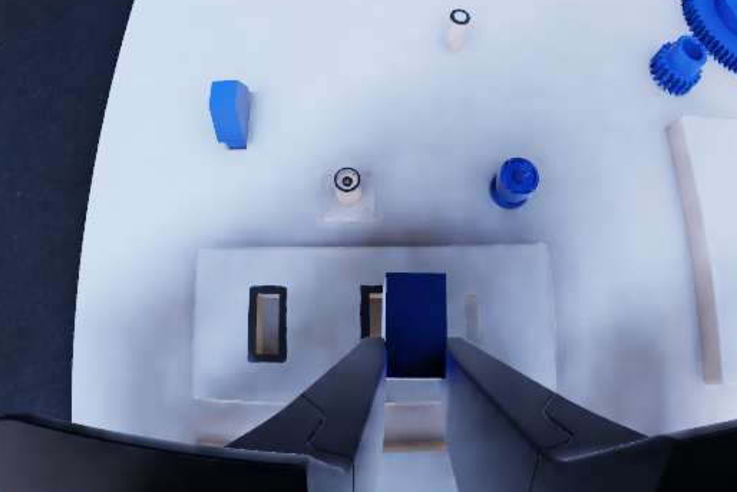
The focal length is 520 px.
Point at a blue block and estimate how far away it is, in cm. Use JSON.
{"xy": [425, 336], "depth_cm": 9.7}
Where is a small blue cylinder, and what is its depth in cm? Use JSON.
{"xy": [518, 180], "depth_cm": 16.7}
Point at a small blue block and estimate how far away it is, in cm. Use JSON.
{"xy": [235, 136], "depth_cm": 17.1}
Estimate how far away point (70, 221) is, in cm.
17.9
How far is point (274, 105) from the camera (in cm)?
19.0
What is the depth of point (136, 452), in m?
0.029
